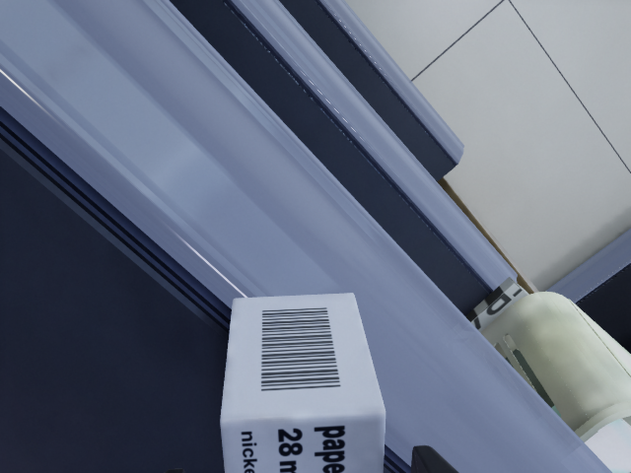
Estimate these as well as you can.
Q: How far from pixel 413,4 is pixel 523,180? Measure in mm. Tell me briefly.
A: Roughly 368 millimeters.
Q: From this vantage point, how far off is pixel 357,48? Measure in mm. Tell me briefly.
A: The camera is 882 millimeters from pixel 357,48.
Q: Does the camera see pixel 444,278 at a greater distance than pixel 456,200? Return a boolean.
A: false
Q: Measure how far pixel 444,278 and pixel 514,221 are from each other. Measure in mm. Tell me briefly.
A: Best guess: 569 millimeters.
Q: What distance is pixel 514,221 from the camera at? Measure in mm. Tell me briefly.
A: The depth is 1128 millimeters.
